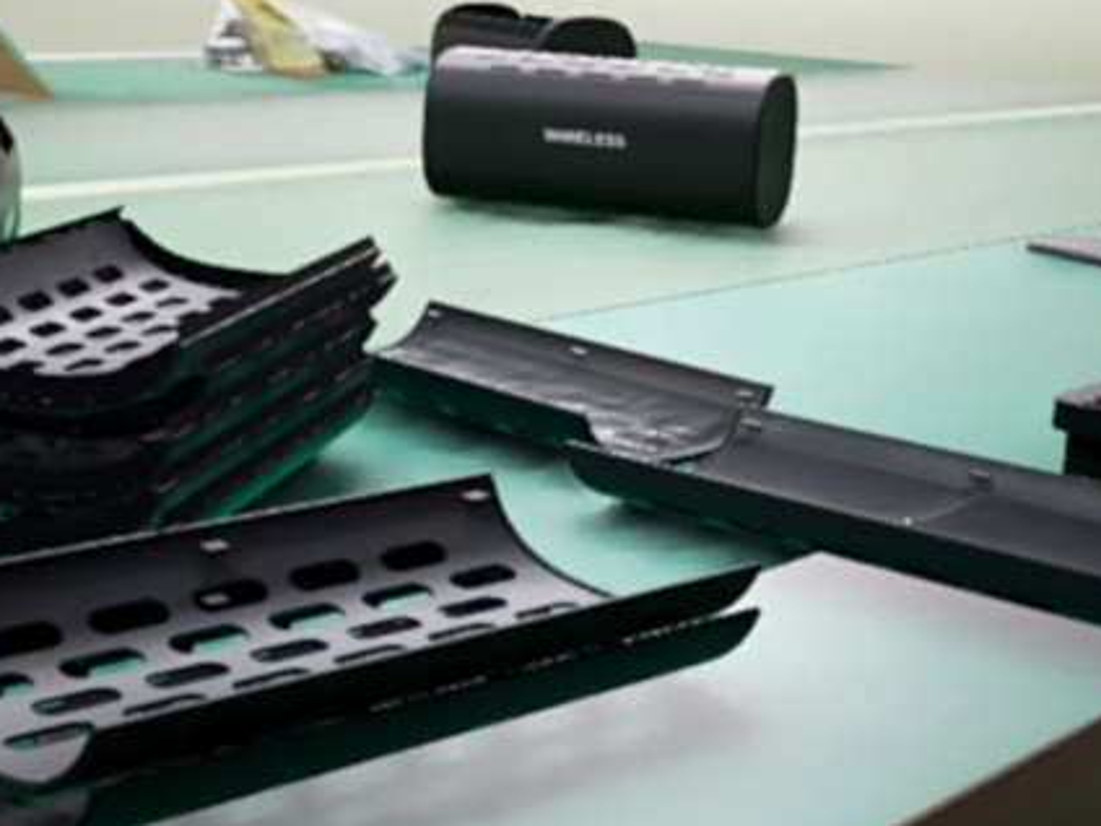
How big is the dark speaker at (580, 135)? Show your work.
True span ≈ 22.0 cm
Edges: (423, 123), (796, 152)
Span in pixels = √((796 − 423)² + (152 − 123)²) = 374 px
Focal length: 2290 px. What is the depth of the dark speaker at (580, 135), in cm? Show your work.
Distance from the camera = focal length × true span ÷ span in pixels = 2290 × 22.0 ÷ 374 = 134.7 cm
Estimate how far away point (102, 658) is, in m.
0.499
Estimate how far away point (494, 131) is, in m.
1.332
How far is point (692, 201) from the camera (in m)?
1.301
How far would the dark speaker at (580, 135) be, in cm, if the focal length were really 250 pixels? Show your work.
Distance from the camera = focal length × true span ÷ span in pixels = 250 × 22.0 ÷ 374 = 14.7 cm
